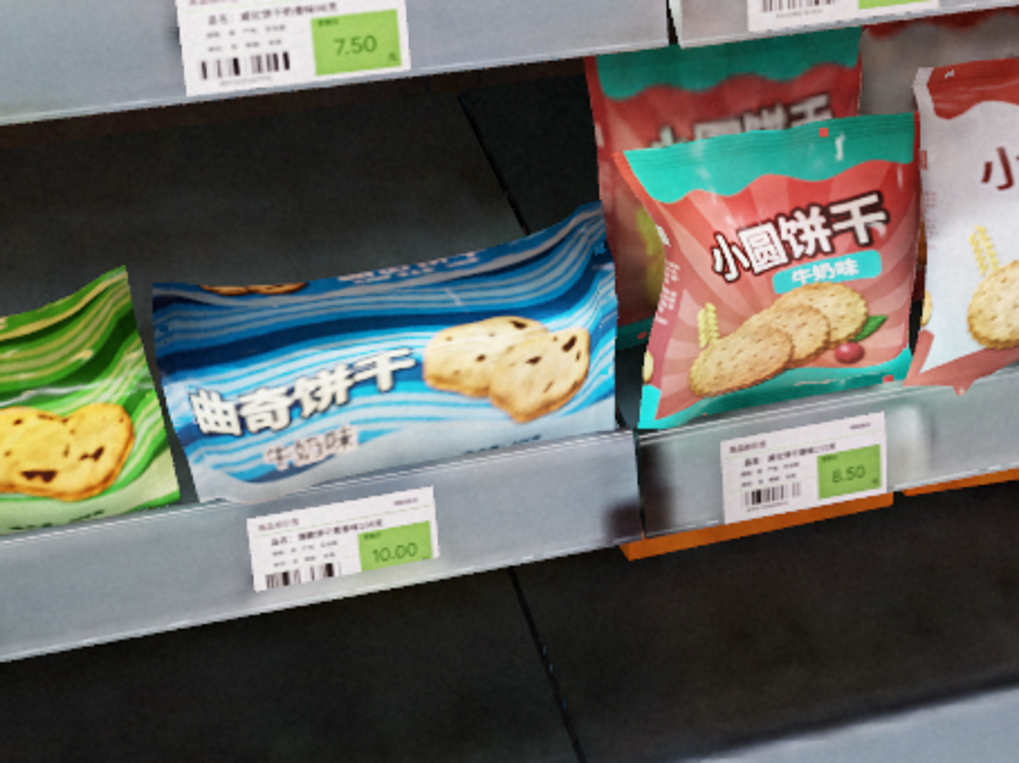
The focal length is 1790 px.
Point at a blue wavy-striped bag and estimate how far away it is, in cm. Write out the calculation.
Location: (521, 328)
Opposite edges: (166, 400), (616, 316)
Size in pixels = sqrt((616 - 166)**2 + (400 - 316)**2) = 458 px
Actual size ~ 19.6 cm
Depth = focal length * actual size / size in pixels = 1790 * 19.6 / 458 = 76.6 cm
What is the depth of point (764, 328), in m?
0.766
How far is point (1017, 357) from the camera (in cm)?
83.1
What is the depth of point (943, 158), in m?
0.797
